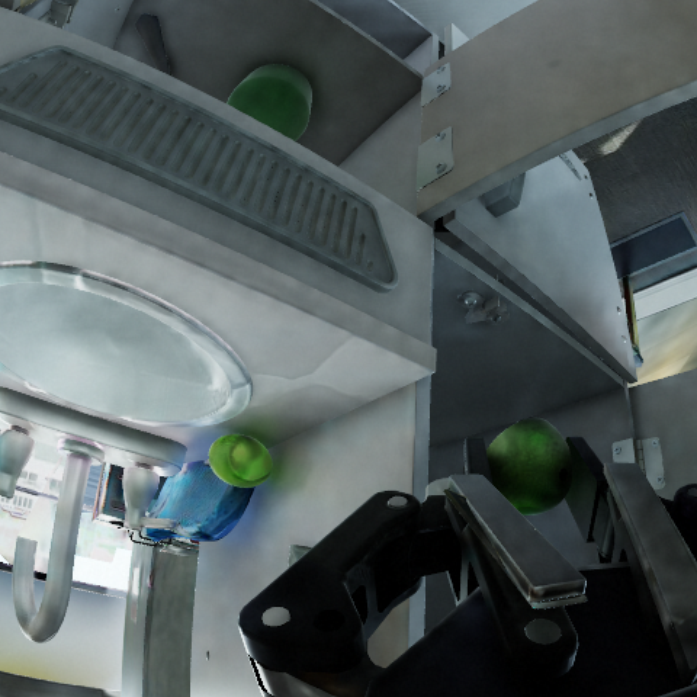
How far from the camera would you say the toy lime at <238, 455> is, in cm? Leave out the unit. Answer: 27.5
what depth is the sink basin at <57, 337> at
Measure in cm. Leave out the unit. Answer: 26.2
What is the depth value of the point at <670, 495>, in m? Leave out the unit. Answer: 0.303
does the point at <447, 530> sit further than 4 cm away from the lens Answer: Yes.
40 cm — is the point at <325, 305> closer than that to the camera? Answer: Yes.
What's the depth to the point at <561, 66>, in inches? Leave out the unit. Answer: 8.3
